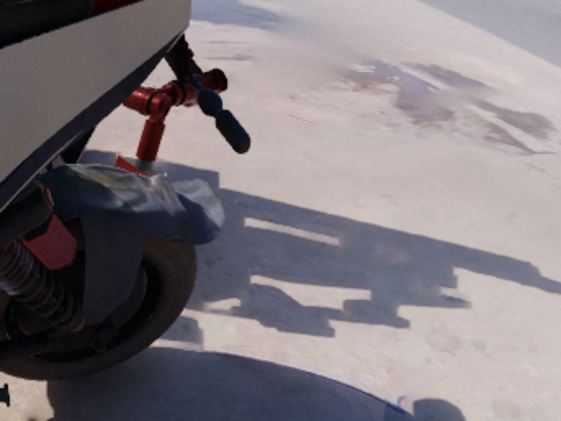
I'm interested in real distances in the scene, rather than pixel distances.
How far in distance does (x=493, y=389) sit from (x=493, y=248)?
0.684 m

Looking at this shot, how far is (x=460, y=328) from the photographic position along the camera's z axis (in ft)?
4.070

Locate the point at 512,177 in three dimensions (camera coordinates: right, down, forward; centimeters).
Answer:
(106.1, -15.8, 229.4)

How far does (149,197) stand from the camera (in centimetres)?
74.7

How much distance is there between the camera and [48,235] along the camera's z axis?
54.7 centimetres

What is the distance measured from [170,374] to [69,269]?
0.334 m

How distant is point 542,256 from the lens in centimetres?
167.4

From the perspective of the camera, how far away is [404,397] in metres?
1.013

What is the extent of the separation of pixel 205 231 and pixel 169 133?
4.002 ft

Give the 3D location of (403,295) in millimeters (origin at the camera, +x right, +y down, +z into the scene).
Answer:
(310, 215, 1321)

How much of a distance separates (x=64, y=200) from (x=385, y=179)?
147.5cm

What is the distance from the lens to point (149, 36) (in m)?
0.502

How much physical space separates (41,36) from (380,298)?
1059 mm

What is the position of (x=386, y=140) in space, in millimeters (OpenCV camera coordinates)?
(471, -316, 2343)

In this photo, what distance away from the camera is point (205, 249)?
1333mm

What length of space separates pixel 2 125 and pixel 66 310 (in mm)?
312

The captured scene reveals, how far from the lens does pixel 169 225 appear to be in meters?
0.743

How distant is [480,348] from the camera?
3.887 feet
